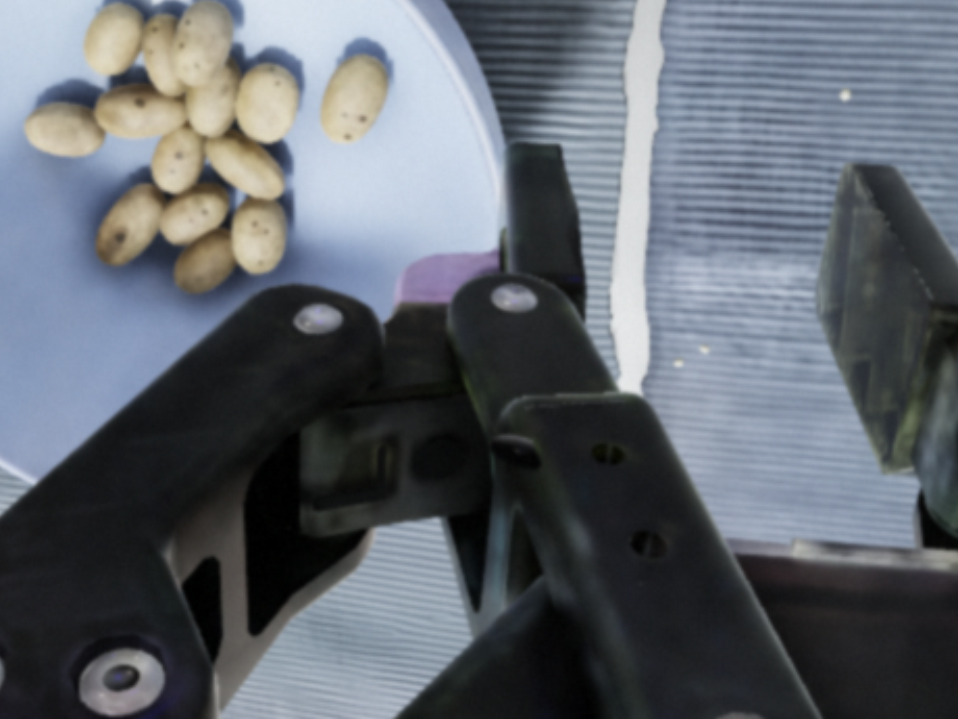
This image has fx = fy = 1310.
How much distance separates the camera from pixel x=779, y=230, in m?
=> approx. 0.312 meters
How much distance separates the camera from pixel x=36, y=392, in m?
=> approx. 0.313 meters
Give the two-axis move, ignoring depth, that centers the gripper on pixel x=36, y=392. Report lengths in m.
=> left by 0.130 meters and down by 0.104 meters
lateral offset of pixel x=779, y=230 from the gripper fingers, in m?
=> right by 0.045 meters
